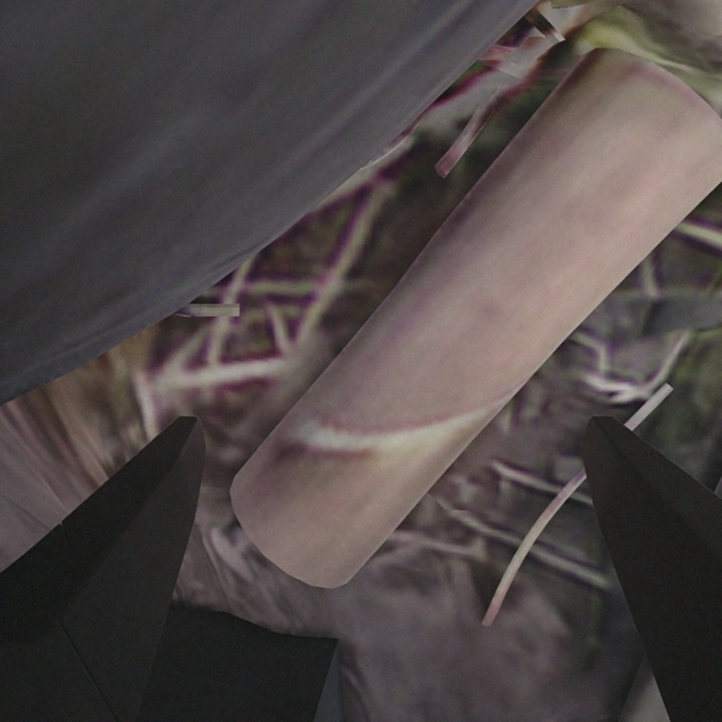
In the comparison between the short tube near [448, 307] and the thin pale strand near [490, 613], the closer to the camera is the short tube.
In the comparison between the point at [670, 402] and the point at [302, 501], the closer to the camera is the point at [302, 501].
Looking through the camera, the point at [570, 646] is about 15.9 centimeters away.
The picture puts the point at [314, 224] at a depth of 15.1 centimeters.
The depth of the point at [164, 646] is 17.4 centimeters.
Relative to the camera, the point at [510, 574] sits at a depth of 16.1 centimeters.
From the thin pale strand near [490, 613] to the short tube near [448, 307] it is 9.7 centimeters.
